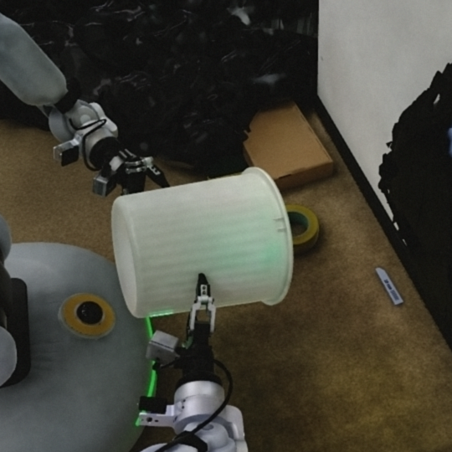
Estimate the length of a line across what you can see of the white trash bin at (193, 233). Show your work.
Physical size ≈ 32.3 cm
Opposite edges: (115, 260), (291, 231)
Size in the image = √((291 - 115)² + (260 - 231)²) = 178 px
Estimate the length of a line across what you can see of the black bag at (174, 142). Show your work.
Physical size ≈ 15.6 cm
Opposite edges: (168, 163), (185, 110)
Size in the image = √((185 - 168)² + (163 - 110)²) = 56 px
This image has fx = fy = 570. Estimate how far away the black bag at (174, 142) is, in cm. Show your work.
Distance from the camera = focal length · physical size / size in the image = 570 · 15.6 / 56 = 158.8 cm
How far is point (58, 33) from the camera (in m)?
1.633
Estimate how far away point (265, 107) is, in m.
1.617
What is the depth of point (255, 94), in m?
1.581
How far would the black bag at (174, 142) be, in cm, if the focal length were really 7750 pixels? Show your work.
Distance from the camera = focal length · physical size / size in the image = 7750 · 15.6 / 56 = 2158.9 cm
